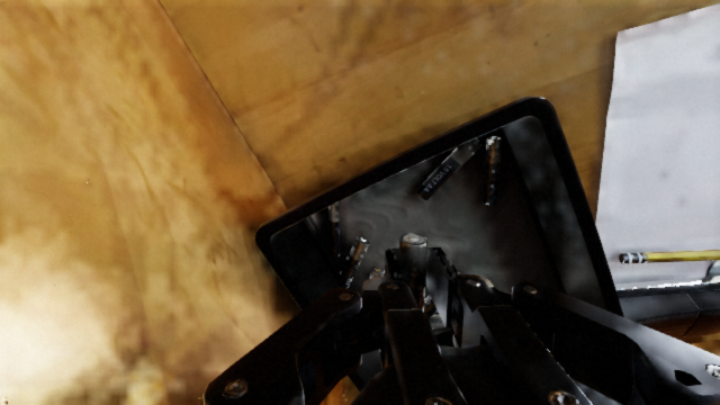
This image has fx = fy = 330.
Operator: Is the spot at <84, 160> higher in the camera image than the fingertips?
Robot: yes
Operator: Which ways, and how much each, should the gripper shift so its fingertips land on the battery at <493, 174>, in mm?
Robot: right: 58 / up: 39 / forward: 48
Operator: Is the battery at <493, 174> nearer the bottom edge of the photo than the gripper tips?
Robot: no
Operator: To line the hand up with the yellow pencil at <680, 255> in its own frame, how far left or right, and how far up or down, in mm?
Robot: right: 207 / down: 24
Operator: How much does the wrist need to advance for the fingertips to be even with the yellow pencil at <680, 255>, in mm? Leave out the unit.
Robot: 64
